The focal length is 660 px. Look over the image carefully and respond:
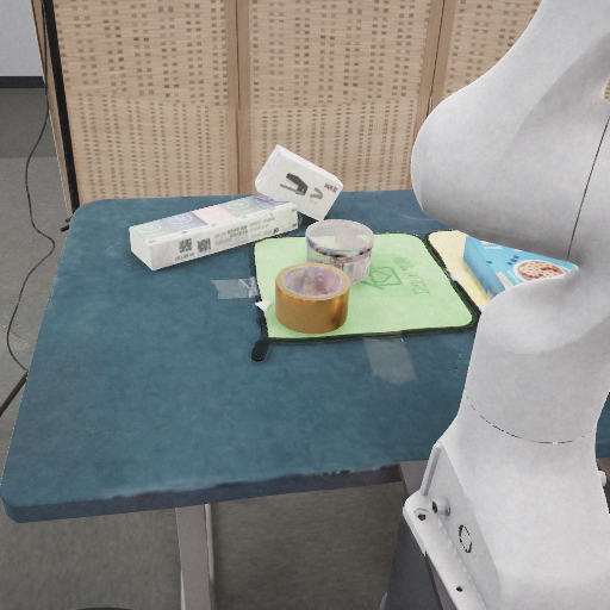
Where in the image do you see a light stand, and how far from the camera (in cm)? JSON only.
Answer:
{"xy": [53, 44], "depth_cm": 135.2}

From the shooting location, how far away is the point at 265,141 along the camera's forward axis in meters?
1.73

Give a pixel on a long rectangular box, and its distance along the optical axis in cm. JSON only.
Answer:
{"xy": [186, 235], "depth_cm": 101.5}

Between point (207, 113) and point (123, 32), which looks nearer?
point (123, 32)

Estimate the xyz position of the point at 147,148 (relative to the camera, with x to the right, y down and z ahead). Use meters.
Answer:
(-0.390, -0.387, 1.630)

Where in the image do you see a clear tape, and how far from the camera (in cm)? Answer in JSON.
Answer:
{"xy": [391, 366], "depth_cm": 82.7}

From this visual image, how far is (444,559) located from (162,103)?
1322 mm

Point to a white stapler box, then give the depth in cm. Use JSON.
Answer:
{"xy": [287, 172], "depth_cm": 111.1}

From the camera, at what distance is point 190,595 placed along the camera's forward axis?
49.87 inches

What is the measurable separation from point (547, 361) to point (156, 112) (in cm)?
133.9

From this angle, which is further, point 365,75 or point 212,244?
point 365,75

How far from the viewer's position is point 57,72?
4.532ft

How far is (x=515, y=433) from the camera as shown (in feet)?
1.71

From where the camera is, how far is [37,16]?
4.532ft

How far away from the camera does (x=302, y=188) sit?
1.13 meters

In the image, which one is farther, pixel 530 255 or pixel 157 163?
pixel 157 163

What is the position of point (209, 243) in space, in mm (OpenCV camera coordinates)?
(-152, -97, 1045)

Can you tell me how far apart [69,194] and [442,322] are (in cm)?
100.5

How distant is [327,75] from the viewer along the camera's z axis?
5.401ft

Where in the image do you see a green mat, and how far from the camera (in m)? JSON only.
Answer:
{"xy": [391, 284], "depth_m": 0.991}

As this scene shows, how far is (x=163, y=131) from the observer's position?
162.8 cm

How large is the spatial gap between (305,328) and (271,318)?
5.9cm
